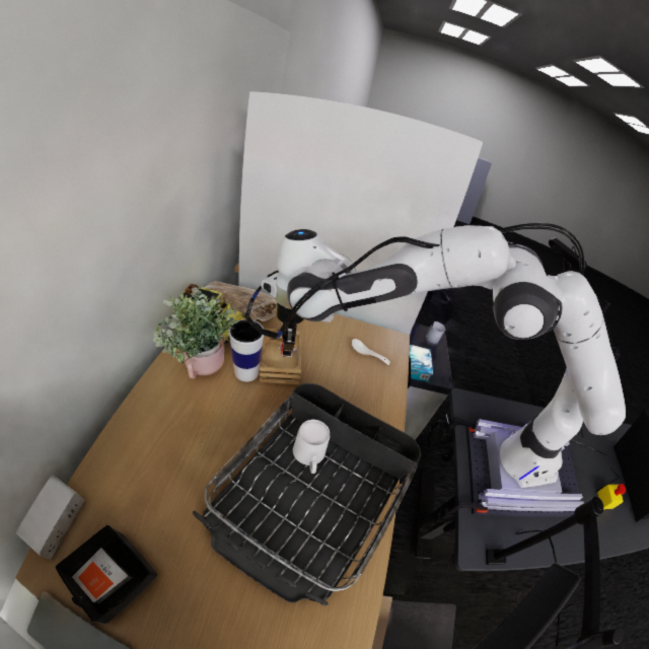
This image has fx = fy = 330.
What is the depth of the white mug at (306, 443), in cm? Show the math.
Physical span ≈ 6.7 cm
Edge pixels: (295, 440), (326, 450)
Apparent span = sqrt((326 - 295)^2 + (450 - 440)^2) = 33 px
Depth = focal length * physical span / apparent span = 330 * 6.7 / 33 = 67.0 cm
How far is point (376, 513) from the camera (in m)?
0.590
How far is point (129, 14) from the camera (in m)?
0.356
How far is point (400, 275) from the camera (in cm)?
52.8
